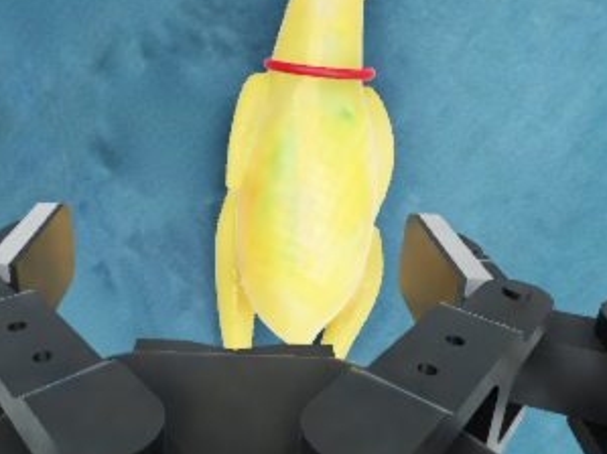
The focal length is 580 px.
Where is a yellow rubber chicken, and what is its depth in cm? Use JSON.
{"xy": [323, 268], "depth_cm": 24.0}
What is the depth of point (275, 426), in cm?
7.3
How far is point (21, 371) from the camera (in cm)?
7.3
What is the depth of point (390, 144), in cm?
25.1
